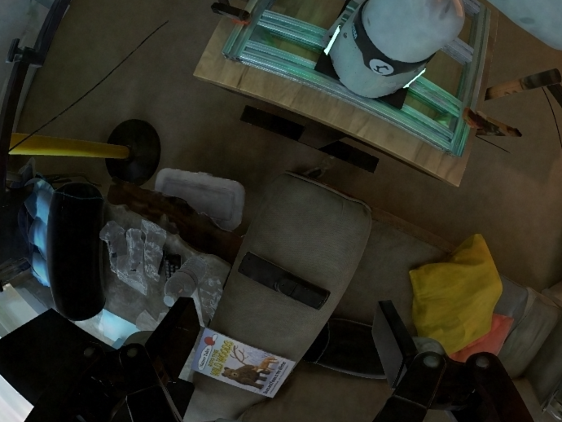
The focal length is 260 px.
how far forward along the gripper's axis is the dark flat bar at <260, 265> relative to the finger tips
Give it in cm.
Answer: 33.8 centimetres.
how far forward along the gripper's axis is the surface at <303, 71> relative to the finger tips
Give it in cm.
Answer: 34.1 centimetres.
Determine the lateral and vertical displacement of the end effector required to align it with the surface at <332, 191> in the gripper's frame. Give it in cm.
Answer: Right: 7.4 centimetres, then down: 2.6 centimetres.
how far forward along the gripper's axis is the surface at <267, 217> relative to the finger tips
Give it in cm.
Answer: 39.4 centimetres.
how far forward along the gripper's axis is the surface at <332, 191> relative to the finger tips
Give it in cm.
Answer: 41.2 centimetres.
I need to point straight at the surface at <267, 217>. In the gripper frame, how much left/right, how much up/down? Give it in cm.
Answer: Left: 6.0 centimetres, then down: 7.7 centimetres.
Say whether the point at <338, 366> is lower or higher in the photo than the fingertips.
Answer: Lower.
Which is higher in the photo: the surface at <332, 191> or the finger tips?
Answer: The surface at <332, 191>.
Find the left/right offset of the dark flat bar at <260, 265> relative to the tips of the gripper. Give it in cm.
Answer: Left: 7.1 centimetres.
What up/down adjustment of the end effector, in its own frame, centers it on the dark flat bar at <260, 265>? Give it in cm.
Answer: Down: 15.8 centimetres.
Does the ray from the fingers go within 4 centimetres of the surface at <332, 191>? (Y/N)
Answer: N.
